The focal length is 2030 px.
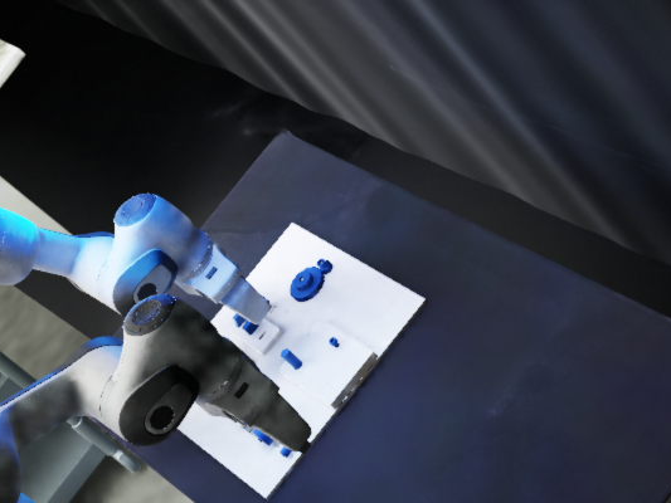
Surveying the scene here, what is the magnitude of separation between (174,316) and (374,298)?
0.74m

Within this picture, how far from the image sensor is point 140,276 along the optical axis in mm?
3002

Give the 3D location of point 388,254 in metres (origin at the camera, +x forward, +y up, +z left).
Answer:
(3.189, -0.005, -0.083)

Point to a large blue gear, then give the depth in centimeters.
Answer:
(310, 289), 322.5 centimeters

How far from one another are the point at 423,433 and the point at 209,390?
50.4 centimetres

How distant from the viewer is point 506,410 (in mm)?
2848

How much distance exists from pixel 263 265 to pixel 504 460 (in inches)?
27.75

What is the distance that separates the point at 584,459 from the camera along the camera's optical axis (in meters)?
2.71

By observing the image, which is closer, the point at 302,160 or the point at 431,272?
the point at 431,272

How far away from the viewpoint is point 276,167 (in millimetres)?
3494

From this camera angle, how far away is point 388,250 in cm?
319.5

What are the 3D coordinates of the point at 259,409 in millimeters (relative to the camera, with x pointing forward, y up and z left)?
(2497, -194, 93)

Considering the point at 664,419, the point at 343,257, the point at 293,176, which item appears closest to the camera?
the point at 664,419

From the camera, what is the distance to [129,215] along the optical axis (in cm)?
301.3

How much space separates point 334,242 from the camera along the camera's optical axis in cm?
328.6

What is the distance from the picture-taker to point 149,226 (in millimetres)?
3003

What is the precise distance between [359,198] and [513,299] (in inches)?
17.29

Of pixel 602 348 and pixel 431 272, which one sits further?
pixel 431 272
